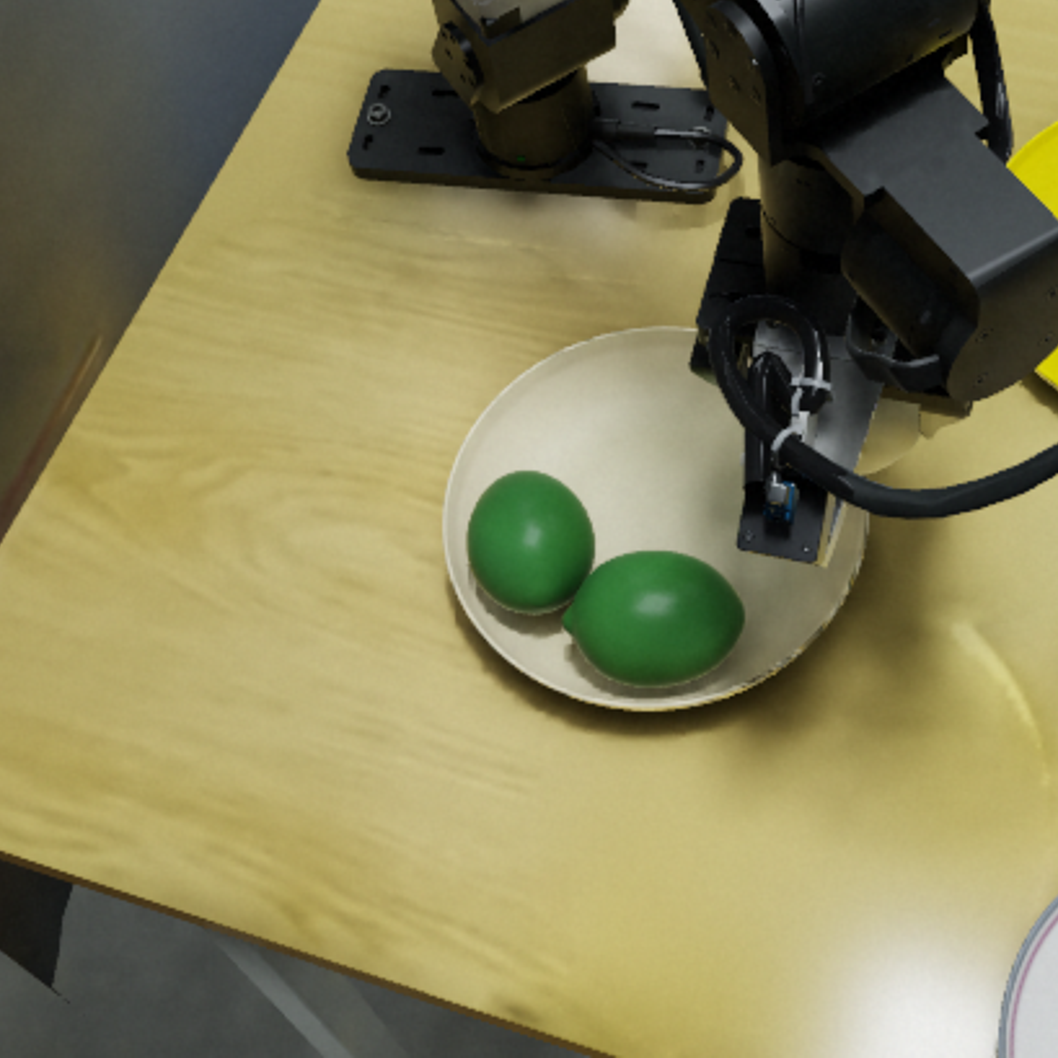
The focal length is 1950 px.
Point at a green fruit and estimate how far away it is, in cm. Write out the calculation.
Location: (629, 624)
Edges: (600, 673), (710, 563)
Size in the image = sqrt((710 - 600)^2 + (673 - 563)^2) = 156 px
Physical size: about 6.6 cm
Distance = focal length * physical size / size in the image = 1950 * 6.6 / 156 = 82.5 cm
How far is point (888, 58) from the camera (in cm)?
60.0
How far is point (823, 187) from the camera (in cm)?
65.0
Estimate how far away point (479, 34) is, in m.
0.897
